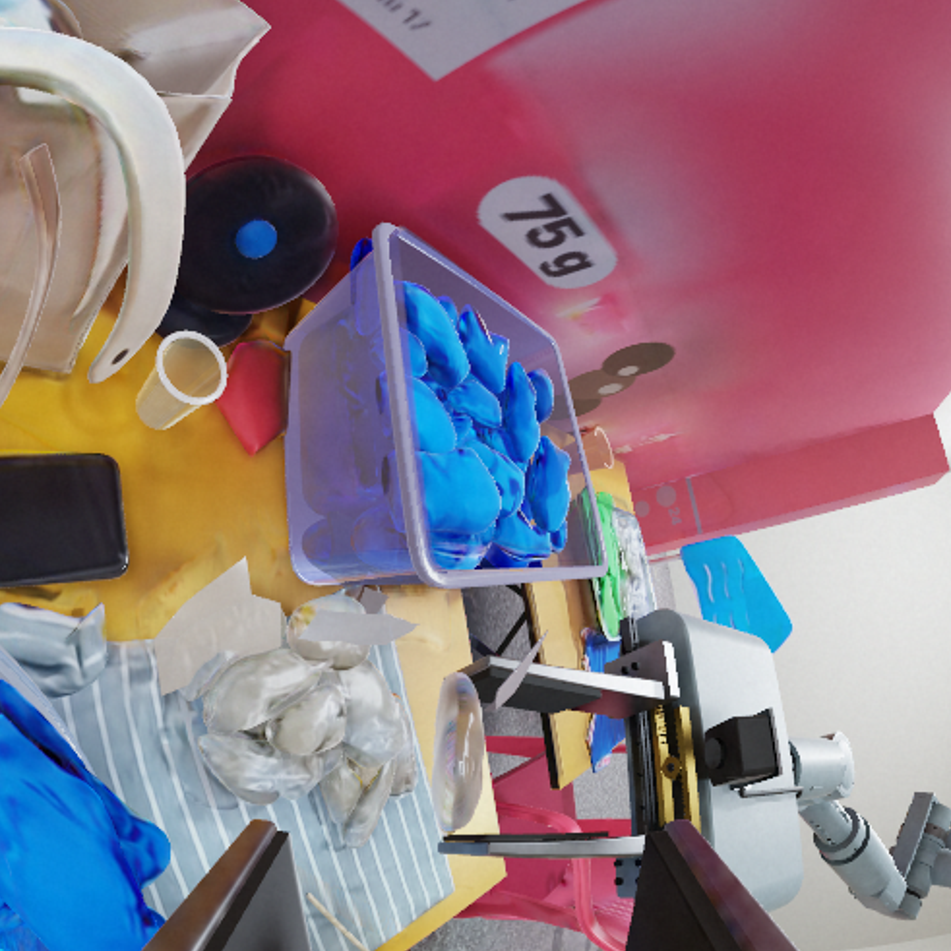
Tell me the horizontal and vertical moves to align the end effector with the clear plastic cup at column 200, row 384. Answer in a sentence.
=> Lining up the fingers on the clear plastic cup at column 200, row 384 means moving them 18.0 centimeters left and 15.1 centimeters up.
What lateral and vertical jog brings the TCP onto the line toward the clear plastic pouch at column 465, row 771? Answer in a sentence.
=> Lining up the fingers on the clear plastic pouch at column 465, row 771 means moving them 0.1 centimeters left and 0.7 centimeters up.
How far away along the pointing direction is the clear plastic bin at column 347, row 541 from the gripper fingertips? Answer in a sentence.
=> In the pointing direction, the distance still to close between the jaws and the clear plastic bin at column 347, row 541 is 27.2 centimeters.
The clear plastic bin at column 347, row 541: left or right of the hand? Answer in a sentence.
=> To bring the tool in line with the clear plastic bin at column 347, row 541, nudge it left.
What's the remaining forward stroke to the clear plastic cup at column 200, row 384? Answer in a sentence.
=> The approach depth from the fingertips to the clear plastic cup at column 200, row 384 is about 25.4 centimeters.
